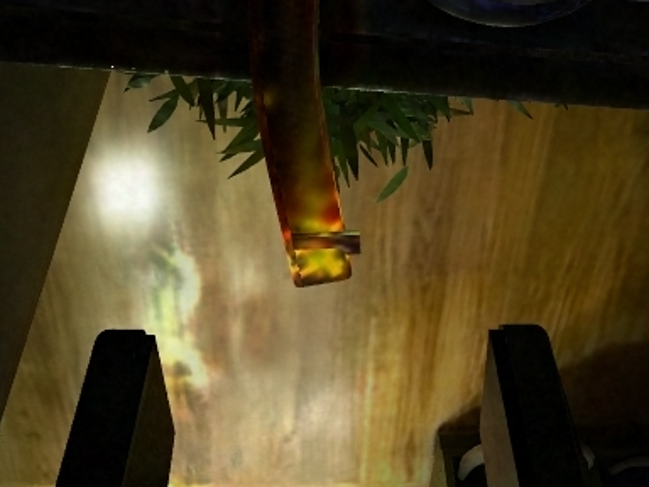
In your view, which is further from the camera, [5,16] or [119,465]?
[5,16]

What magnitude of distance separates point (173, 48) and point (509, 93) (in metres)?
0.05

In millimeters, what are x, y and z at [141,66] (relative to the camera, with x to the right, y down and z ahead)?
(-27, -26, 132)

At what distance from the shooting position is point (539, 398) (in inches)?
4.24

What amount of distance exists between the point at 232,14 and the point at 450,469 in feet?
4.53

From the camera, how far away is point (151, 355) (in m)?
0.12

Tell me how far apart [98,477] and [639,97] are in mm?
96

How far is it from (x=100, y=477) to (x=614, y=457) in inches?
58.37

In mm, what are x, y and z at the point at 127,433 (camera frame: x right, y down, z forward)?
(-23, 23, 106)

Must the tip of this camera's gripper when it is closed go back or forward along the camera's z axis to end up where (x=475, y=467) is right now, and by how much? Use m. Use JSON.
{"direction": "forward", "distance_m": 1.292}

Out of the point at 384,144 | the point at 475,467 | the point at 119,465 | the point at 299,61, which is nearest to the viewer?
the point at 119,465

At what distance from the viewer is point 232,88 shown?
0.52m

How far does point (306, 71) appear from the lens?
0.12 m

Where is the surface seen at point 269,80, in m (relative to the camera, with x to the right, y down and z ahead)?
(-0.008, -0.023, 0.126)

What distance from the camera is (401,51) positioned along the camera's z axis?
5.17 inches

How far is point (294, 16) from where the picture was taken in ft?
0.40

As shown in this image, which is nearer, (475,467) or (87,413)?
(87,413)

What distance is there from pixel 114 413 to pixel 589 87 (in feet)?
0.28

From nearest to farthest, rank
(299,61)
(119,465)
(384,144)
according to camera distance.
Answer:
(119,465) → (299,61) → (384,144)

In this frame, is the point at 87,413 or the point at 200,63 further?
the point at 200,63

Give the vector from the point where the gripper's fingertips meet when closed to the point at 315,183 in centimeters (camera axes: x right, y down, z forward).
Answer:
(-0.1, -2.5, 0.7)

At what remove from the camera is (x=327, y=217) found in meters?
0.14

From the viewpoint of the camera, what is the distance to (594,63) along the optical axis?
0.13 m

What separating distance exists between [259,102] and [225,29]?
0.01 m

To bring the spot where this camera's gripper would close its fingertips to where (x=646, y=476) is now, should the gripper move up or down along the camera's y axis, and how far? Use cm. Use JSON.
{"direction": "down", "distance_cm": 35.9}

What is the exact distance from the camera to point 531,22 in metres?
0.12

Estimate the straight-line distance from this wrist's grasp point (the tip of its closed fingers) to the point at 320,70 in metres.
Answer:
0.04
